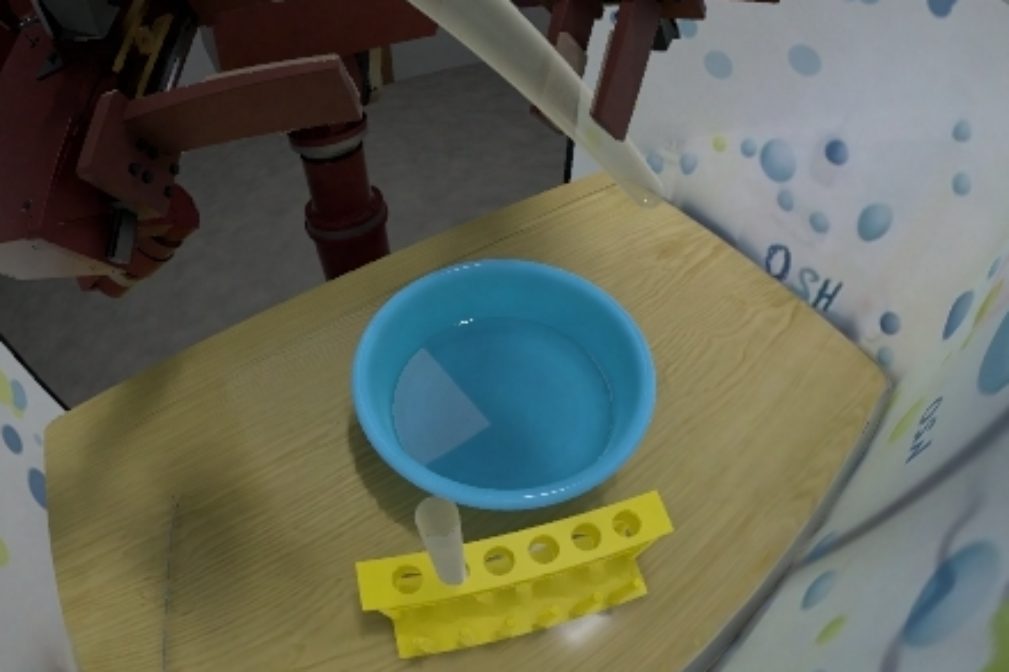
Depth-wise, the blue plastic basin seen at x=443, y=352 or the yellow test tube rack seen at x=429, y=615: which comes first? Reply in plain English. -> The yellow test tube rack sits closer.
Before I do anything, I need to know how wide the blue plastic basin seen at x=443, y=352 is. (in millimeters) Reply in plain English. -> Maybe 261 mm.
